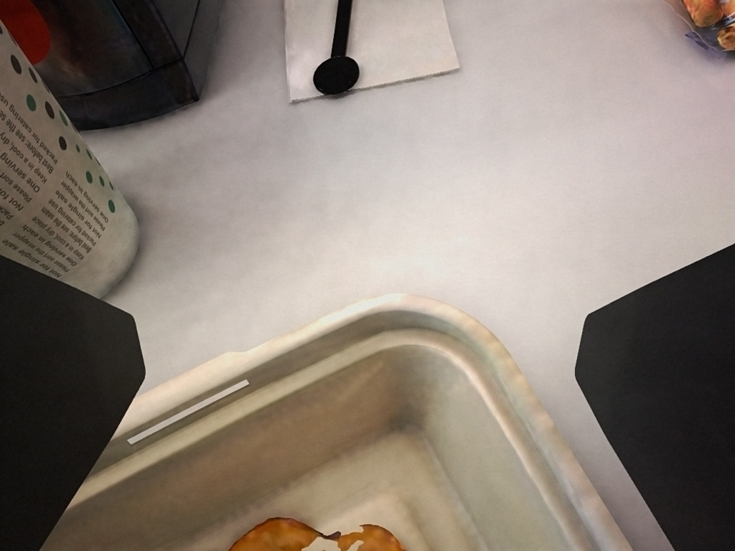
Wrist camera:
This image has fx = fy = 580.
From where the picture was taken, the spot at pixel <571, 481> is about 130 mm away.
The camera sees the black coffee scoop at <334, 74> at a depth of 267 mm.
From where the picture was taken, the spot at pixel <278, 97> is about 273 mm away.
The depth of the spot at pixel <641, 21> is 260 mm.
Seen from the camera, the spot at pixel <186, 491> lies at a depth of 160 mm.
The camera sees the spot at pixel <347, 311> at a depth of 145 mm.
The camera is separated from the spot at pixel <64, 450> by 69 mm.
The spot at pixel <39, 507> has a depth from the camera of 65 mm.
